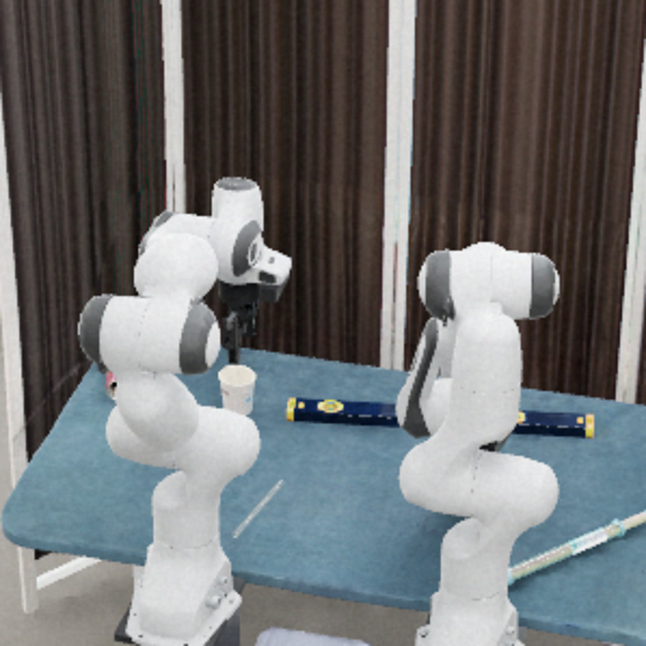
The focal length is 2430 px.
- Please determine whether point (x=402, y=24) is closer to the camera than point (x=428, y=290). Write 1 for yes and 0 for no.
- 0
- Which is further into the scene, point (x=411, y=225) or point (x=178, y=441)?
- Point (x=411, y=225)
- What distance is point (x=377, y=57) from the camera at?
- About 4.80 metres
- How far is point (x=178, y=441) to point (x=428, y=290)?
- About 0.46 metres
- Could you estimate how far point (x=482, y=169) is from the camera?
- About 4.92 metres
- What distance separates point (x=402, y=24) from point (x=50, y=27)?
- About 0.68 metres
